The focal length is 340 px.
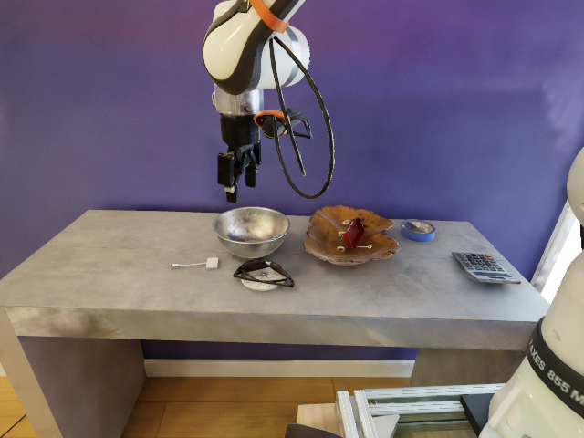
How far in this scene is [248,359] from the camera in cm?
139.7

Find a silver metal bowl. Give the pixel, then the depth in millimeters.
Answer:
(251,234), 948 millimeters

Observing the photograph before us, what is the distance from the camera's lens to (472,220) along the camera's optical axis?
1123mm

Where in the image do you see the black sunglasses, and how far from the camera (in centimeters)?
(255,265), 78.9 centimeters

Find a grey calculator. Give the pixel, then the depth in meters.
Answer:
(490, 265), 0.836 meters

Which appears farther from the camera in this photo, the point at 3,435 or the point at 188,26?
the point at 3,435

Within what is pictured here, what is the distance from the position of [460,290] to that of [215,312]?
540 millimetres

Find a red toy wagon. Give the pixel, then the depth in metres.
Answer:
(350, 239), 0.896 metres

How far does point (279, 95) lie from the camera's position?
0.406 meters

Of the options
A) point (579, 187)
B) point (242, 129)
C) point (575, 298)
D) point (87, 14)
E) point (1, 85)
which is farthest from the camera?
point (1, 85)

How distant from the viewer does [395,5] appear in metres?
0.839

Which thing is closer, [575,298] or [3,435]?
[575,298]

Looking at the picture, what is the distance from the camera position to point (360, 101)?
3.088ft

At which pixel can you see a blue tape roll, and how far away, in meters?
(415,237), 0.959 meters

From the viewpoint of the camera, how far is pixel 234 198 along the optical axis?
0.677 m

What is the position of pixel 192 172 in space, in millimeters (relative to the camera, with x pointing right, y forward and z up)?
(-295, 1024, 138)

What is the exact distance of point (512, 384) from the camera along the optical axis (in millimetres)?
390

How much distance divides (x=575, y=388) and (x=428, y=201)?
31.93 inches

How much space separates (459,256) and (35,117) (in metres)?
1.191

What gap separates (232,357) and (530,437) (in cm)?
118.6

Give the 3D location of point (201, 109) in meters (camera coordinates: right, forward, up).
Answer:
(-0.249, 0.940, 0.301)

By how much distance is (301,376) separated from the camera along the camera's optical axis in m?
1.433
